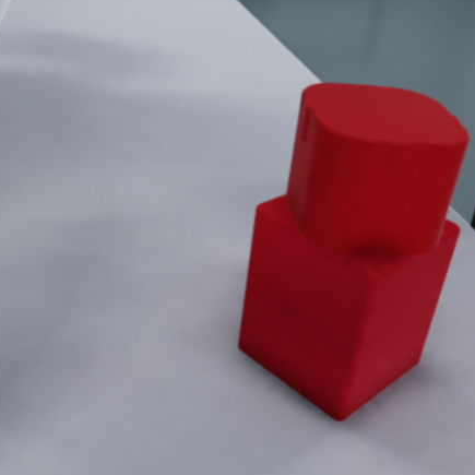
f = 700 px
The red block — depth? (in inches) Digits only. 4.9
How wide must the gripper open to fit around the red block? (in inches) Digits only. 1.7
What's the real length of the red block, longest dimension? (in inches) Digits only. 2.6
